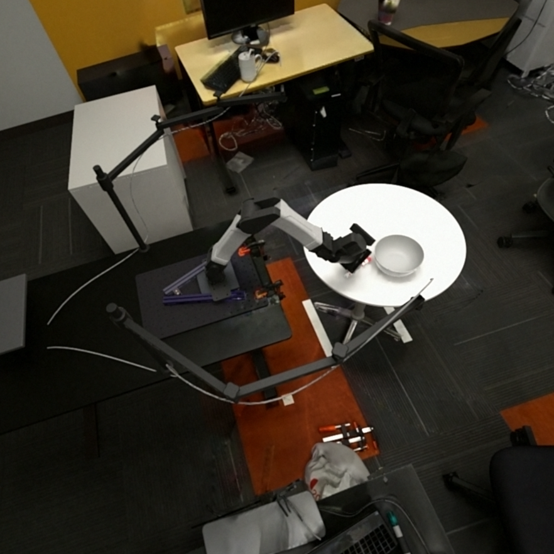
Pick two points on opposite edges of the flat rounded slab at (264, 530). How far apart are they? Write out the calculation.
True size ~ 25.6 cm
Opposite edges: (206, 550), (300, 519)
Size in pixels = sqrt((300 - 206)**2 + (550 - 519)**2) = 99 px
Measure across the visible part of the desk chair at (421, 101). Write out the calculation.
True size ~ 74.8 cm
Opposite edges: (406, 185), (432, 45)
Size in pixels = sqrt((432 - 406)**2 + (185 - 45)**2) = 142 px
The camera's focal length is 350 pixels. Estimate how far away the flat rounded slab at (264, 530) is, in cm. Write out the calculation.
Depth = focal length * true size / size in pixels = 350 * 25.6 / 99 = 90.5 cm
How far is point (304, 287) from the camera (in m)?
2.165
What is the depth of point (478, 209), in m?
2.319
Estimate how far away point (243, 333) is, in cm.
123.7
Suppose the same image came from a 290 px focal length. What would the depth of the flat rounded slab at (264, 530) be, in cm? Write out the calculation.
Depth = focal length * true size / size in pixels = 290 * 25.6 / 99 = 75.0 cm
